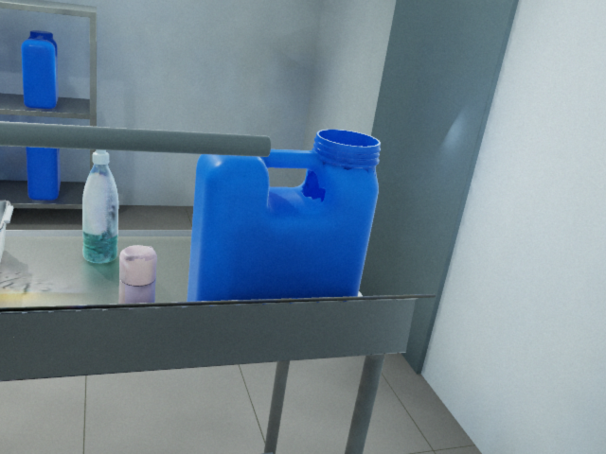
[request] Measure the straight-line distance from the white bottle at pixel (101, 228) to pixel (585, 400). Answer in m.
[reply] 1.47 m
[request] Estimate the distance from the camera to pixel (549, 122). Answer in m.
[reply] 1.91 m
[request] Which one is closer up, pixel (585, 400) or the white bottle at pixel (101, 228)?
[reply] the white bottle at pixel (101, 228)
[request] Which lies at the greater depth: pixel (148, 261) or pixel (504, 286)?
[reply] pixel (504, 286)
[request] Work out how far pixel (148, 261) is from pixel (549, 122). Answer in m.
[reply] 1.47 m
